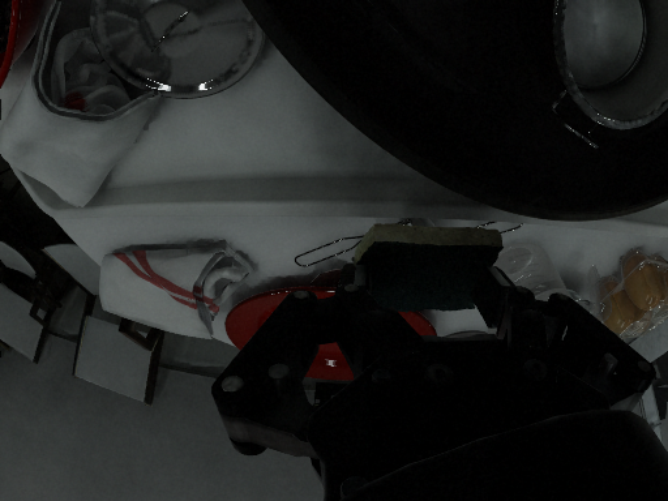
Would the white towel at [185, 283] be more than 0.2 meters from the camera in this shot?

Yes.

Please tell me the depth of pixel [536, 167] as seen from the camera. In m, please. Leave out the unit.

0.142

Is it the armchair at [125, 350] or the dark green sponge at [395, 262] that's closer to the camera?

dark green sponge

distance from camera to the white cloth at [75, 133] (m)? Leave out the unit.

0.119

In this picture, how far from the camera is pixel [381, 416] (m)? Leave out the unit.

0.063

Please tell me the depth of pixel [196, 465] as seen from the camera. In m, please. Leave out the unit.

0.937

